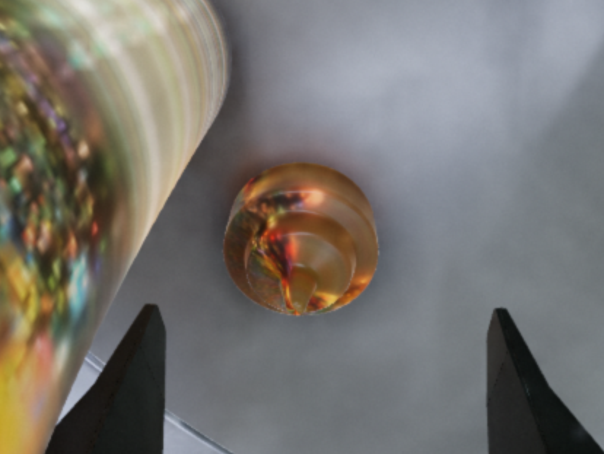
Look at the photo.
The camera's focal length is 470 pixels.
point [512, 264] along-axis offset from fingertips = 71 mm
point [512, 264] lateral offset from jaws = Right 80 mm
point [571, 8] observed depth = 146 mm
point [571, 8] lateral side relative to the gripper = Right
